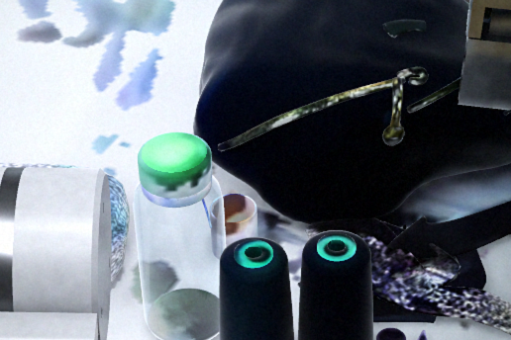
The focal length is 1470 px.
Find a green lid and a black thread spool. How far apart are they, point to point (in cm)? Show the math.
Green lid: pixel (168, 152), depth ≈ 103.8 cm
Black thread spool: pixel (324, 336), depth ≈ 104.7 cm
Gap in the image plane ≈ 17.1 cm
Depth gap = 104.7 - 103.8 = 0.9 cm
Distance = √(gap in the image plane² + depth gap²) = √(17.1² + 0.9²) = 17.1 cm
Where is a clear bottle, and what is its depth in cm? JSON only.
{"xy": [170, 273], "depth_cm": 106.8}
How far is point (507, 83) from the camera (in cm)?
78.7
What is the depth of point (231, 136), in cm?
116.7
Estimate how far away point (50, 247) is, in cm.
48.6
